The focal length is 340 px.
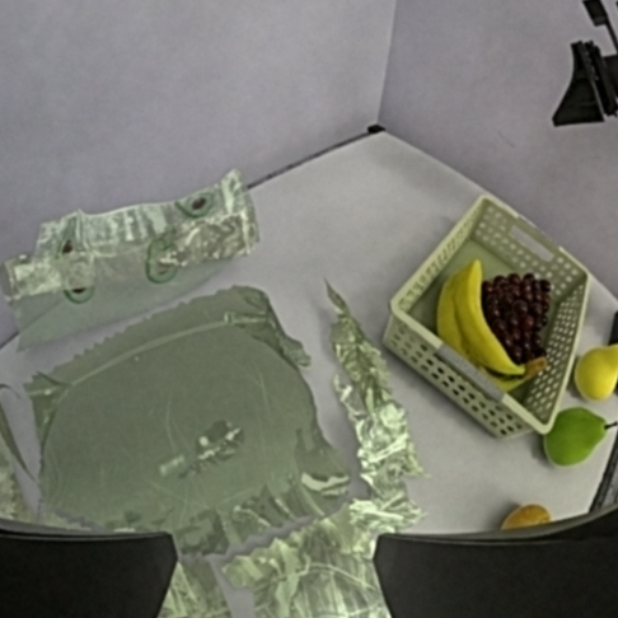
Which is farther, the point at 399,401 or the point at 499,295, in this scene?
the point at 499,295

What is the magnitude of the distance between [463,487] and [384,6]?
0.809 metres

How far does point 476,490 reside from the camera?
300 millimetres

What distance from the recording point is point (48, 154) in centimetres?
28.3

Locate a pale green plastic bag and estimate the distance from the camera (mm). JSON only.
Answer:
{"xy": [204, 405], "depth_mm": 334}

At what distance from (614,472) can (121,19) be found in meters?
0.839

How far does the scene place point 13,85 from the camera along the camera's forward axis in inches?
7.76

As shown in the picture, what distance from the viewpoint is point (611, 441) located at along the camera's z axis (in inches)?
12.84

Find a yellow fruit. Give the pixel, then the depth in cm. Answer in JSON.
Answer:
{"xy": [589, 370], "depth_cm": 33.9}

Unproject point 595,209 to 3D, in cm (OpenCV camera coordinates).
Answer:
(55.5, -19.0, 47.1)

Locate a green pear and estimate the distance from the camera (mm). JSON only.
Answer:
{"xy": [561, 445], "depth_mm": 285}

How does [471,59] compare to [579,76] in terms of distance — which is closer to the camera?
[579,76]

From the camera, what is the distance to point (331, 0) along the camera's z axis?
1.315 ft

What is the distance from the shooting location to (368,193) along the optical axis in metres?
0.556

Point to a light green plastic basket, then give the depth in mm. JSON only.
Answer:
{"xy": [416, 326], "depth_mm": 310}

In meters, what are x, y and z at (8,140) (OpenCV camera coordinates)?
(-0.320, -0.188, 0.231)

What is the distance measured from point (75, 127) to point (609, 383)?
736 mm

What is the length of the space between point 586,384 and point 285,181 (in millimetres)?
565

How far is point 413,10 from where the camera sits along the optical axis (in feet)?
1.570

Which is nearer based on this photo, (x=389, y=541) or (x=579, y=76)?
(x=389, y=541)

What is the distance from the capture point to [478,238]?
0.495 metres
